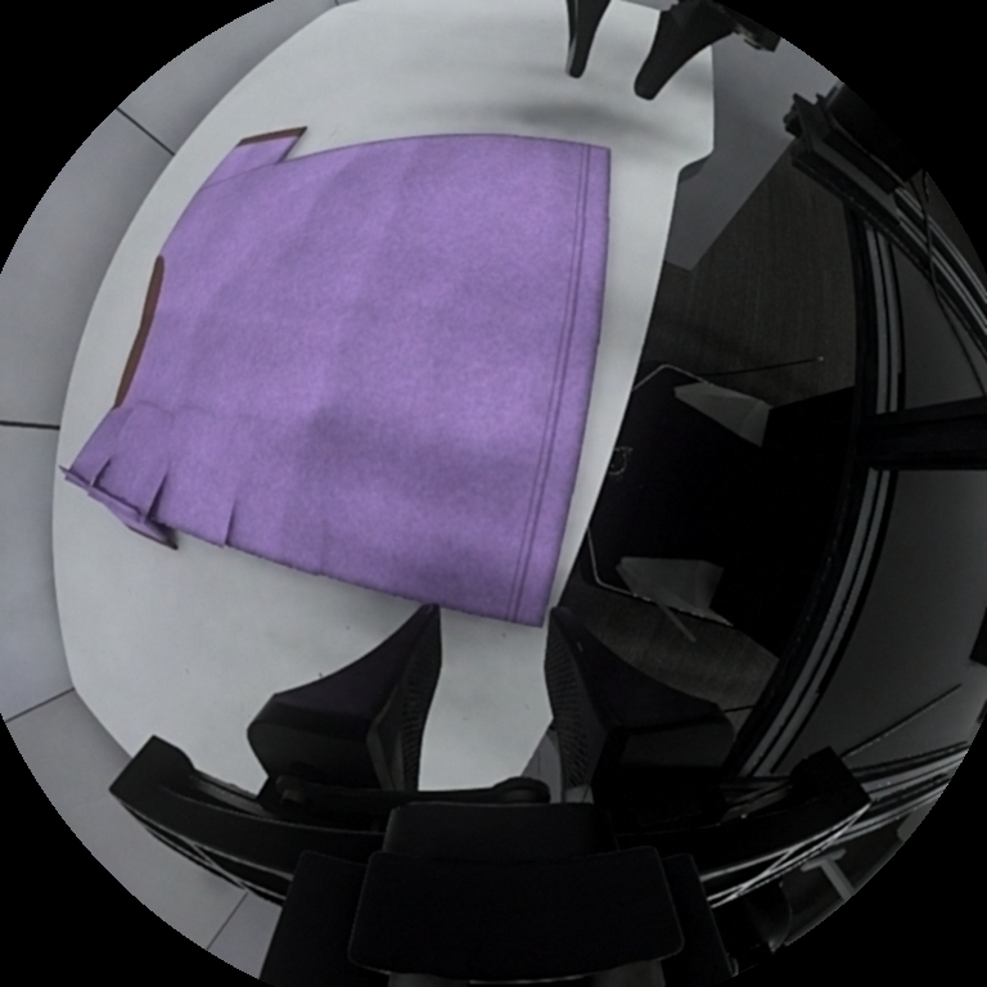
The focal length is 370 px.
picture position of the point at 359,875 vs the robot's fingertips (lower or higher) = Lower
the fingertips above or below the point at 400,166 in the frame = Below
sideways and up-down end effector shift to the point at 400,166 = Left 2.5 inches and up 9.5 inches
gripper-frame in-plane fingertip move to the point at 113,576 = Left 14.2 inches and down 2.2 inches
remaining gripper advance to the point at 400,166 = 4.6 inches
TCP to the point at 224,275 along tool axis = 4.5 inches
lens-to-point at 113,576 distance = 8.4 inches
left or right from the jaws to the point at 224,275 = Left
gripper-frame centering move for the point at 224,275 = Left 7.7 inches and up 7.1 inches
